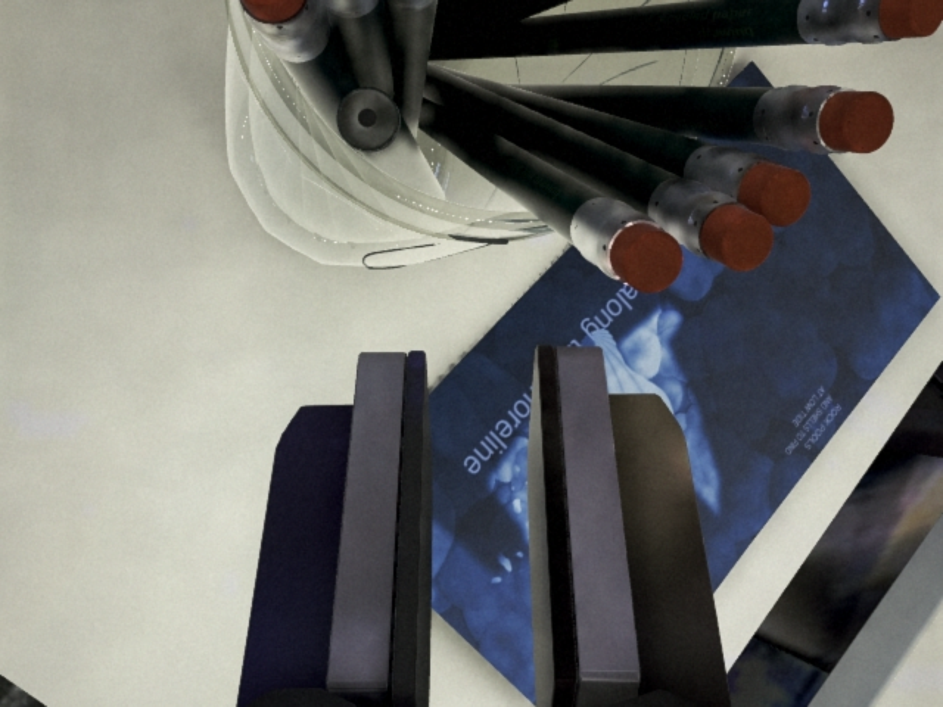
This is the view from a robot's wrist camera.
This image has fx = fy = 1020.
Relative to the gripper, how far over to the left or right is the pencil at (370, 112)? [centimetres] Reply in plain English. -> 1.2 centimeters to the left to line up with the pencil at (370, 112).
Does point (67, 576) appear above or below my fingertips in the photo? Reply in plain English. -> In the photo, point (67, 576) is below the fingertips.
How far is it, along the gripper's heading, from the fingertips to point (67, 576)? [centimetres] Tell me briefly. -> 7.1 centimeters ahead.
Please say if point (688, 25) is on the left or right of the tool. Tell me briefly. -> Should be right.
